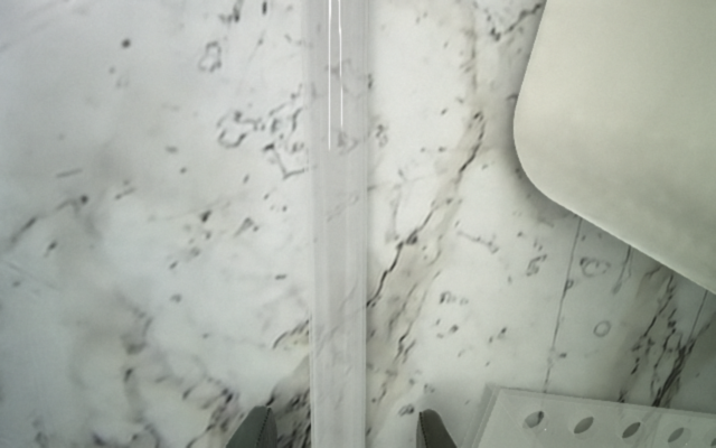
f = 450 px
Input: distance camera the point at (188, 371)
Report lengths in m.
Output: 0.119
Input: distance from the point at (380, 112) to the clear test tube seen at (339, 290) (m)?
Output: 0.043
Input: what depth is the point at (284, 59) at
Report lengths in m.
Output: 0.100
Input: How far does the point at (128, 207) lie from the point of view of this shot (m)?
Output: 0.103
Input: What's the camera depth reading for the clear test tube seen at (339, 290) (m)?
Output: 0.103
